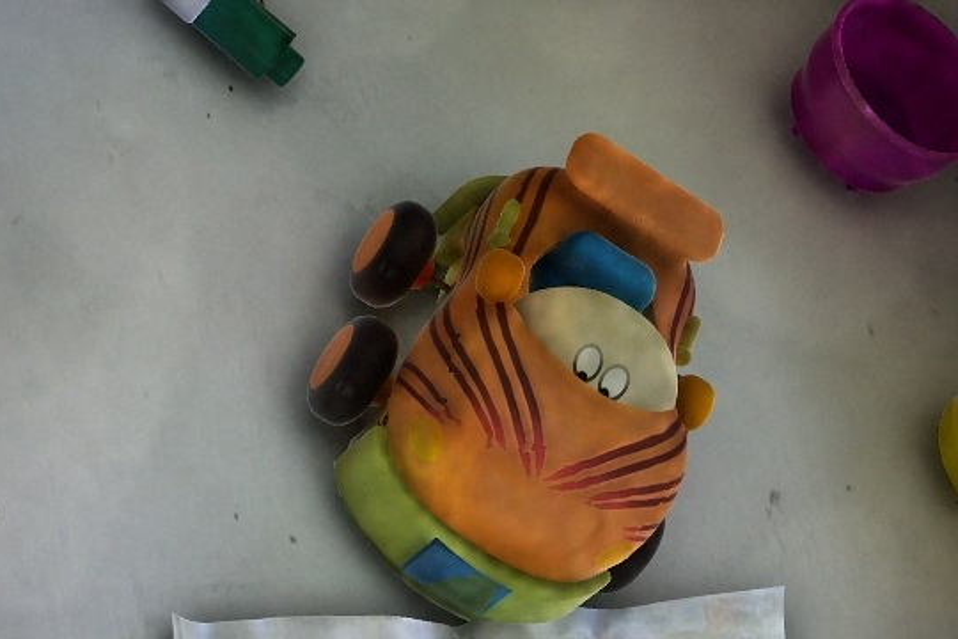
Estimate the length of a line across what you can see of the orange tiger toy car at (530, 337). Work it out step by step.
Physical size ≈ 12.9 cm
Edge pixels: (429, 601), (608, 138)
Size in the image = sqrt((608 - 429)^2 + (601 - 138)^2) = 496 px
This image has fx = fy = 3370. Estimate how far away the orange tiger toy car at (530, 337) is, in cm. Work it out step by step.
Distance = focal length * physical size / size in the image = 3370 * 12.9 / 496 = 87.6 cm
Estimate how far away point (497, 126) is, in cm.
94.7
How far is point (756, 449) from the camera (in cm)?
93.9
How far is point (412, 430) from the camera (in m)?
0.82
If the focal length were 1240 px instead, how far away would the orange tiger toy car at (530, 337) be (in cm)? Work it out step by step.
Distance = focal length * physical size / size in the image = 1240 * 12.9 / 496 = 32.2 cm
